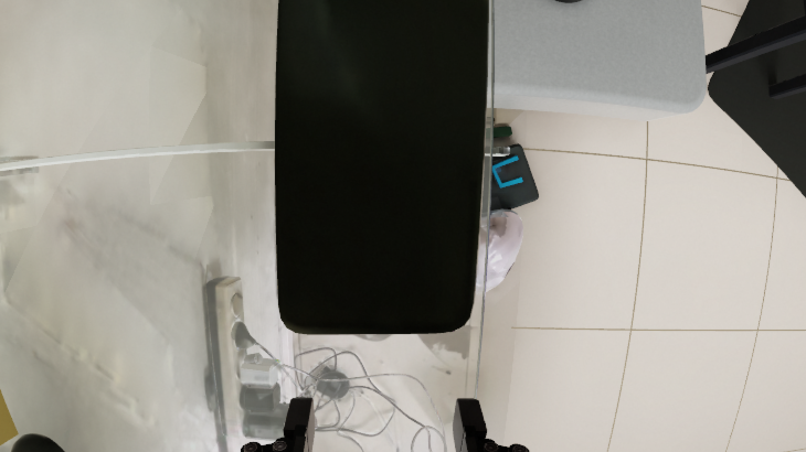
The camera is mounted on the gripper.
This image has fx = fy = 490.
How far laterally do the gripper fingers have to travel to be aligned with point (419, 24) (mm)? right by 13 millimetres
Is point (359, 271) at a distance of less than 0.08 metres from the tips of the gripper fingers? yep
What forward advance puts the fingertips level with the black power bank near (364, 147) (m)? 0.043 metres
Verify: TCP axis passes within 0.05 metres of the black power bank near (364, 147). nope
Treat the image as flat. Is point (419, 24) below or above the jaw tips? above
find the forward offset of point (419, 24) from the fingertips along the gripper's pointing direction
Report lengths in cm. 5.3 centimetres
